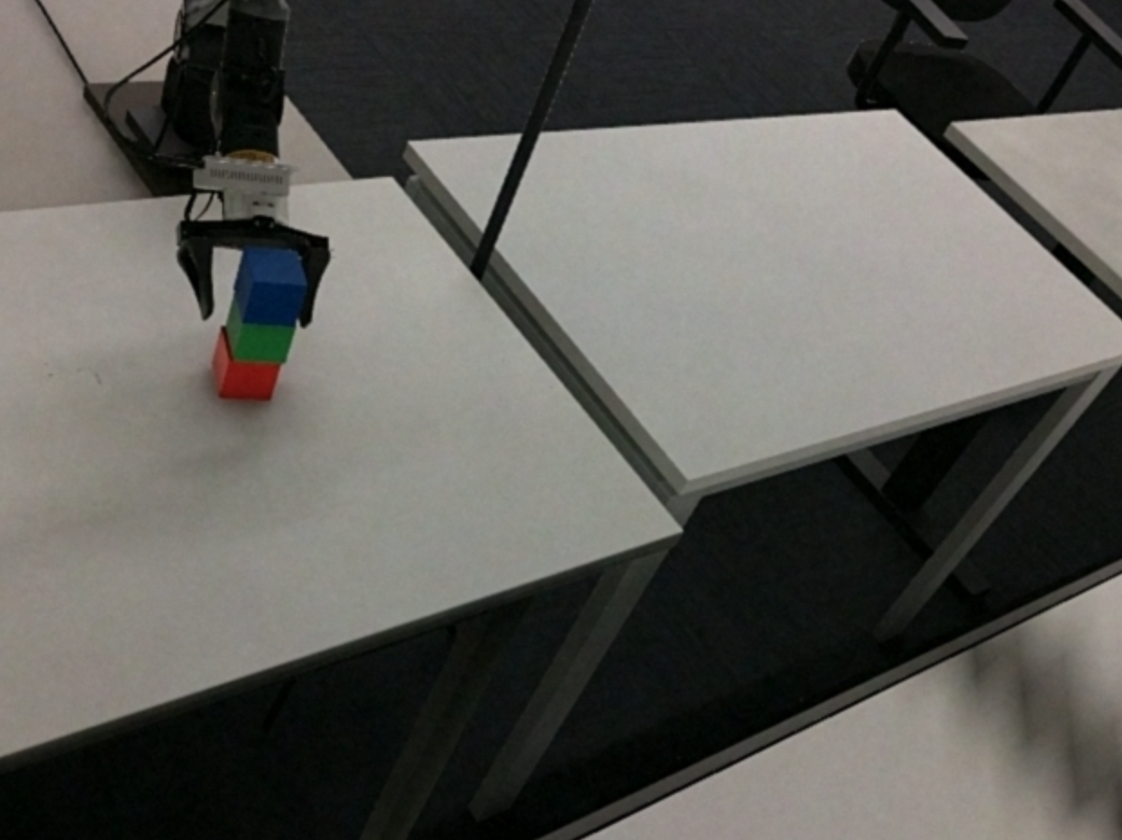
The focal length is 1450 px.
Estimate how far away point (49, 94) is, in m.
1.686
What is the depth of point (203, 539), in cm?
126.5
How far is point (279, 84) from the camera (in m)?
1.421
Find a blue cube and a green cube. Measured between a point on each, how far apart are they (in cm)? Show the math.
Blue cube: at (270, 279), depth ≈ 130.3 cm
Green cube: at (262, 351), depth ≈ 136.3 cm
Offset across the image ≈ 6.3 cm
Depth offset = 136.3 - 130.3 = 6.0 cm
Straight-line distance = √(offset across the image² + depth offset²) = √(6.3² + 6.0²) = 8.7 cm
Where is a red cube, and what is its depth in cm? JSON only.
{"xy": [237, 378], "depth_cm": 137.8}
